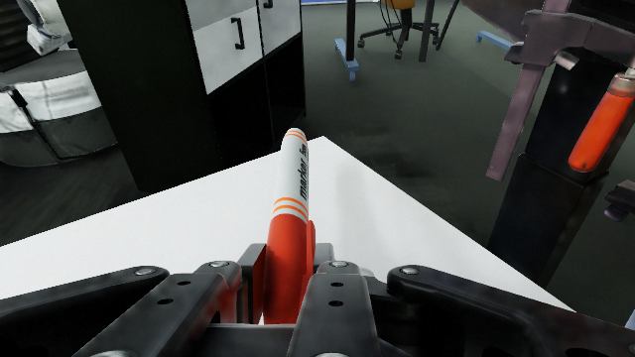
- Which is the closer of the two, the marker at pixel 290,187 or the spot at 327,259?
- the spot at 327,259
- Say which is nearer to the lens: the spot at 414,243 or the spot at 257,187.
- the spot at 414,243
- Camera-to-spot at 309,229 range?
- 14.5 cm
